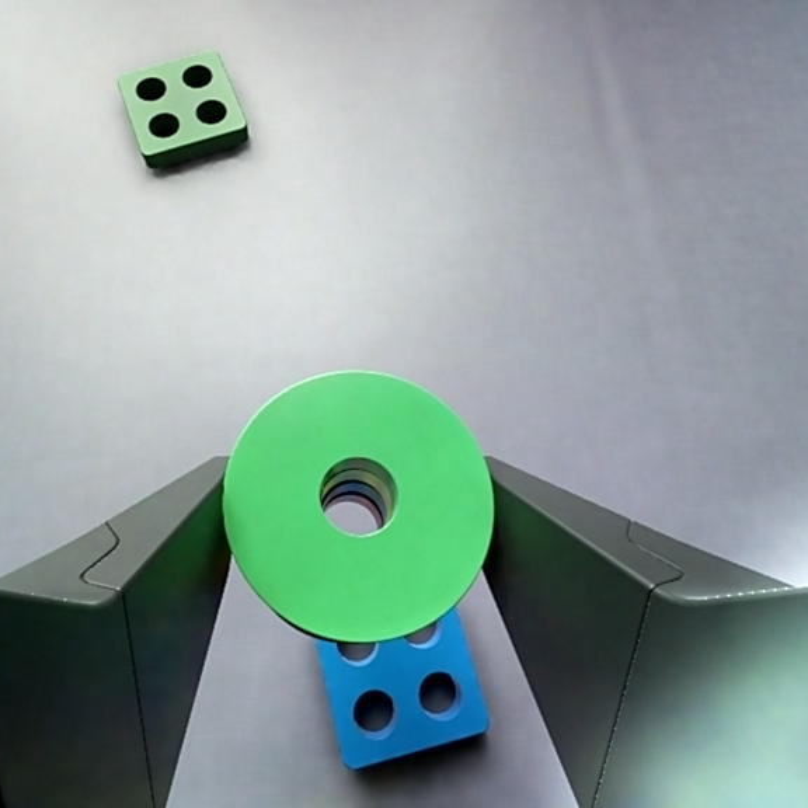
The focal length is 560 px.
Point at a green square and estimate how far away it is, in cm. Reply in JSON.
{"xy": [176, 80], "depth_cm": 23.4}
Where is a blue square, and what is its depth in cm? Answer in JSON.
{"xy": [415, 728], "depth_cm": 16.2}
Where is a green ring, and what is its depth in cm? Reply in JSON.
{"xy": [341, 588], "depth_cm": 8.7}
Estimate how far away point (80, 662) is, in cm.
4.9
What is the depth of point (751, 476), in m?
0.194
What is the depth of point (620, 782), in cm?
6.4
